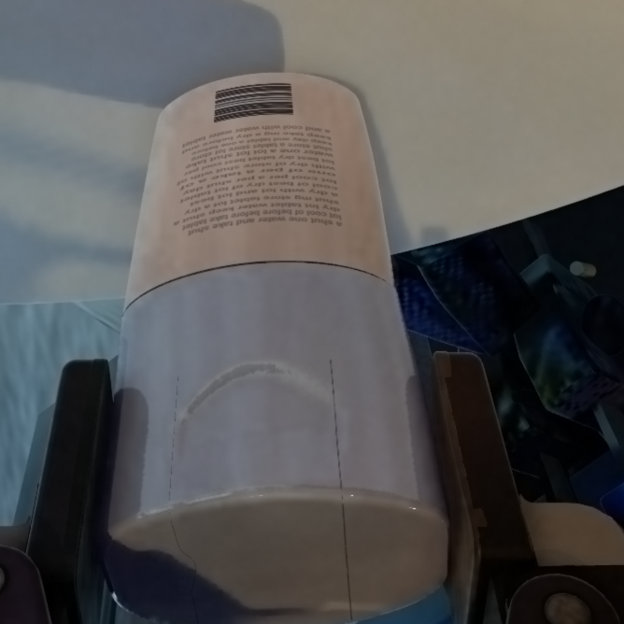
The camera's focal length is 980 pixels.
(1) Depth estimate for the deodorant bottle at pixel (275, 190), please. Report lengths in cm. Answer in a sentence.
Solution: I'd estimate 17.2 centimeters.
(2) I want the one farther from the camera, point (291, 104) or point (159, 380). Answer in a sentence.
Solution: Point (291, 104), it's more distant.
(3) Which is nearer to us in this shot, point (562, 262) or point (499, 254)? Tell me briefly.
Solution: Looks like point (499, 254).
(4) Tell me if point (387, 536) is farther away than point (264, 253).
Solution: no
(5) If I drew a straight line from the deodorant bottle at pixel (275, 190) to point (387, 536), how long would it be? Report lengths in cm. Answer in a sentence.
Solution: That's roughly 7.0 centimeters.
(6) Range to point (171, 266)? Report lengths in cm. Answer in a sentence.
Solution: It's 16.0 centimeters away.
